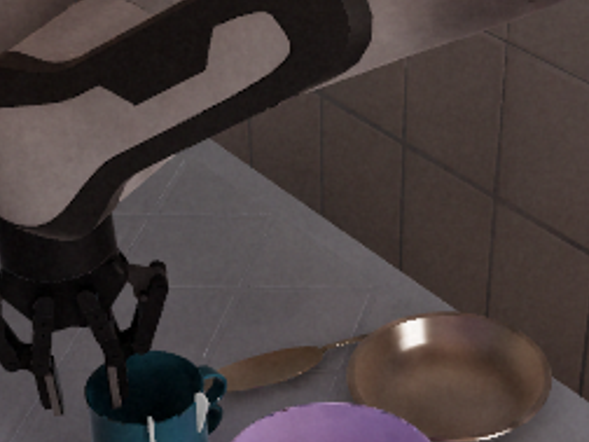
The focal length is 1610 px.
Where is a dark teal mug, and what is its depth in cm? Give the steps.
Position in the image: (162, 401)
Edge pixels: (91, 436), (207, 436)
Size in the image = 207 - 91 = 116 px
Actual size ≈ 8.0 cm
Depth = focal length × actual size / size in the image = 1610 × 8.0 / 116 = 111.0 cm
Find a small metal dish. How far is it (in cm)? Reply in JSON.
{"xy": [480, 396], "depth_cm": 122.8}
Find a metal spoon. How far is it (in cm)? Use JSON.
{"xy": [300, 363], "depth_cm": 126.5}
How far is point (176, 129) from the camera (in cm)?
76.0
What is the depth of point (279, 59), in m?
0.718
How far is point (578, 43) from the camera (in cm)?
209.2
